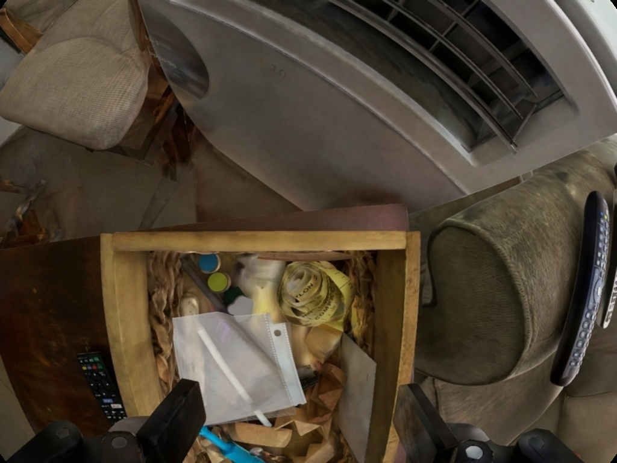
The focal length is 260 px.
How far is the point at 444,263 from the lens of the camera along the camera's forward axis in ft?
0.92

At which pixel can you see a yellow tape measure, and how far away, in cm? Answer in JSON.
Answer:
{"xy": [323, 289], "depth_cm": 21.1}

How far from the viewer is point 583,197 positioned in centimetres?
19.7

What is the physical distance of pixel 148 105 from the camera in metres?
0.77

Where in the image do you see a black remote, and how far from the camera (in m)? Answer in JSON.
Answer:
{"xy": [581, 314], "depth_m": 0.142}

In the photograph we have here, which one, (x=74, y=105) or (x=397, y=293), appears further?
(x=74, y=105)

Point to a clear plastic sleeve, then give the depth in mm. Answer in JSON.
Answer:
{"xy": [233, 360], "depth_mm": 212}

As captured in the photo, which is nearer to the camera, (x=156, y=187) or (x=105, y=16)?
(x=105, y=16)

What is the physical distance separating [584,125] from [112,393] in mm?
481

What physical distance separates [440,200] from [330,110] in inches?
5.58

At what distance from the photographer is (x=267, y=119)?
305 mm

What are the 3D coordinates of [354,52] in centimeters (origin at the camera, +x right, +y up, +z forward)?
(3.4, 13.3, 16.2)

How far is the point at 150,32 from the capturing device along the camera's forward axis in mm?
235

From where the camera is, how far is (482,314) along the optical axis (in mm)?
220

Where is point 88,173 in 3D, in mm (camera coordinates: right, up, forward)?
(-829, 219, 725)

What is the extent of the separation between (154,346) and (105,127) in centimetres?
38.7

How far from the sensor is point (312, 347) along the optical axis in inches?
9.43

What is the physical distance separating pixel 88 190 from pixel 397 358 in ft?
3.51

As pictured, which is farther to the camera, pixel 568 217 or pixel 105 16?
pixel 105 16

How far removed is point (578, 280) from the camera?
0.523 feet
